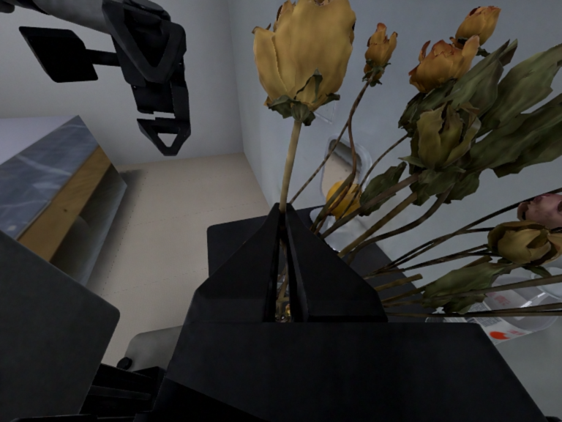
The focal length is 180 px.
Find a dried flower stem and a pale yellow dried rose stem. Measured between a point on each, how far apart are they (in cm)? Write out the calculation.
Dried flower stem: at (456, 284), depth ≈ 7.1 cm
Pale yellow dried rose stem: at (317, 58), depth ≈ 5.8 cm
Difference across the image ≈ 9.8 cm
Depth difference = 7.1 - 5.8 = 1.3 cm
Distance = √(difference across the image² + depth difference²) = √(9.8² + 1.3²) = 9.9 cm
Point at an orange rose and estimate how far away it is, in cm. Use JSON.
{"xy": [383, 55], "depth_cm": 9.8}
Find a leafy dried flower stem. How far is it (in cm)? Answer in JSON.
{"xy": [538, 139], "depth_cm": 6.3}
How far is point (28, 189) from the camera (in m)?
0.929
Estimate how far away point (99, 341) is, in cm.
29.0
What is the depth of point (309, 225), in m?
0.547
